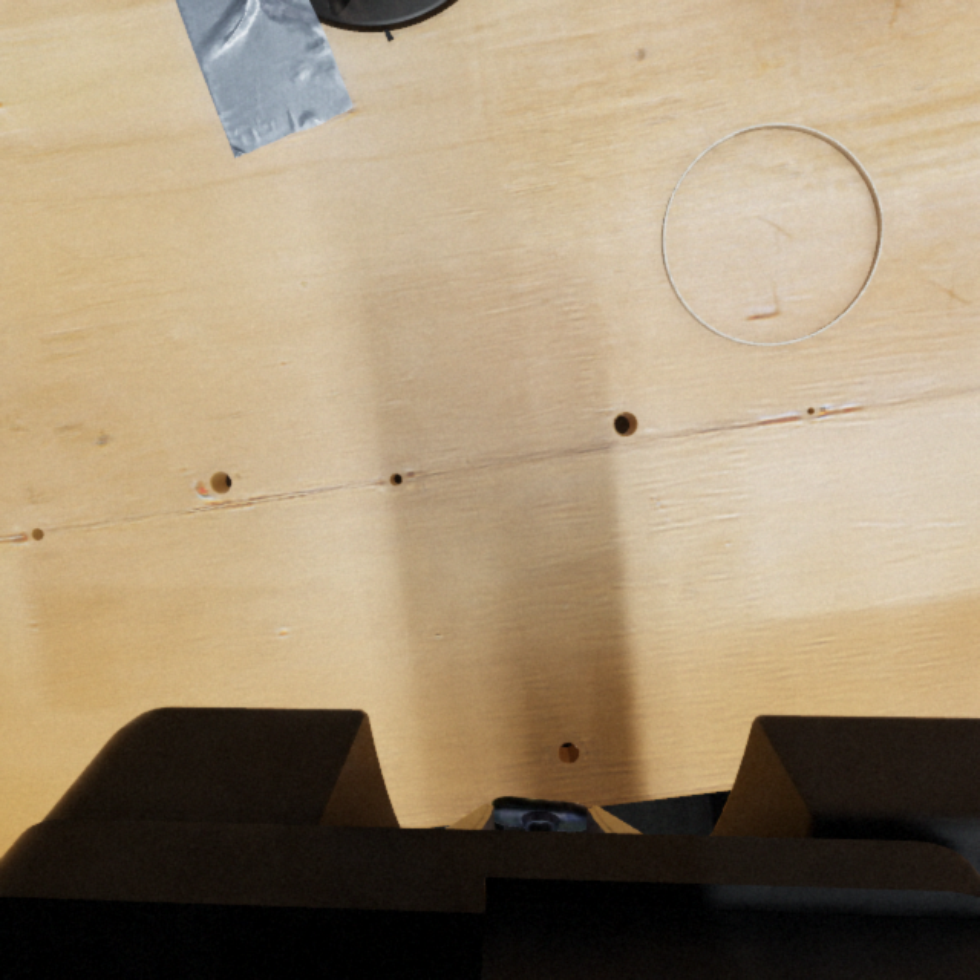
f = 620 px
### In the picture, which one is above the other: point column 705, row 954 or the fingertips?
The fingertips.

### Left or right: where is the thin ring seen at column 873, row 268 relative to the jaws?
Right.

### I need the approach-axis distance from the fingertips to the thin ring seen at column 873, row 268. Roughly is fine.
14 cm.

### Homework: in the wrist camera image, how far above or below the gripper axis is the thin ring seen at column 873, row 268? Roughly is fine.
12 cm up.

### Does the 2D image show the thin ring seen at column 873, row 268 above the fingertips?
Yes.

